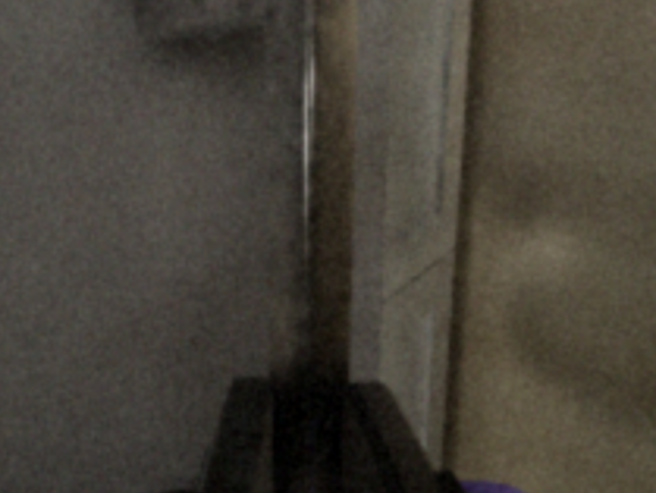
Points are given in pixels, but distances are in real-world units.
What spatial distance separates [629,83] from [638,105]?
2.9 centimetres

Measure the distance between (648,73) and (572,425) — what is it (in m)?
0.50

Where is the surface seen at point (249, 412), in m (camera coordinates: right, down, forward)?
(-0.012, 0.023, 0.092)

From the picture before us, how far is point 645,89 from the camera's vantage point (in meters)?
0.75

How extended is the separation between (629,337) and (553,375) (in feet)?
0.40

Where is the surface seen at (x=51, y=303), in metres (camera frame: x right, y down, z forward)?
(-0.040, 0.008, 0.087)

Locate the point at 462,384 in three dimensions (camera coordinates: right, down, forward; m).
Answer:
(0.208, 0.210, 1.017)

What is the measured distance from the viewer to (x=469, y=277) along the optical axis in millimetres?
953

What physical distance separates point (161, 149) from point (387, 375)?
65.3 cm

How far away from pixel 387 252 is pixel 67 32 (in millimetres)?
571

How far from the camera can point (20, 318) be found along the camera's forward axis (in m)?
0.08

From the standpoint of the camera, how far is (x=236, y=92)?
11.0 centimetres

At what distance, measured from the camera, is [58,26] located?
3.05 inches

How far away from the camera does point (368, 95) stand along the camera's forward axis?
0.500ft

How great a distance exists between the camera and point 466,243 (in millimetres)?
939

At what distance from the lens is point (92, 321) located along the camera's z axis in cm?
9.4

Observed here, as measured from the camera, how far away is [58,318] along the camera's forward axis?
0.292 feet
